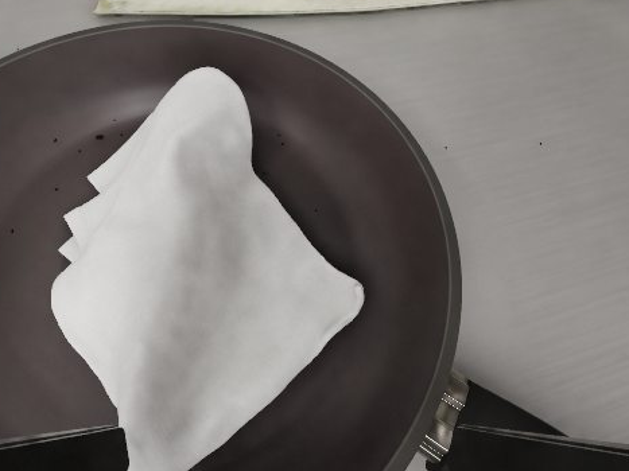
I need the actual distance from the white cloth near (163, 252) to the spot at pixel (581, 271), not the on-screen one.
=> That's roughly 0.270 meters.
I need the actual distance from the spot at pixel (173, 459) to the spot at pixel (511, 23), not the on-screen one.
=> That's roughly 0.457 meters.
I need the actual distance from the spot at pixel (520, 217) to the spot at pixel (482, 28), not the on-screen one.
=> That's roughly 0.209 meters.
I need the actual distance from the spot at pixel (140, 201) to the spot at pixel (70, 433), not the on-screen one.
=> That's roughly 0.147 meters.
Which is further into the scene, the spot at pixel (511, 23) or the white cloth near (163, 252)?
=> I'd go with the spot at pixel (511, 23).
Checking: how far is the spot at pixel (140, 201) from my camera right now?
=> 0.192 meters from the camera.
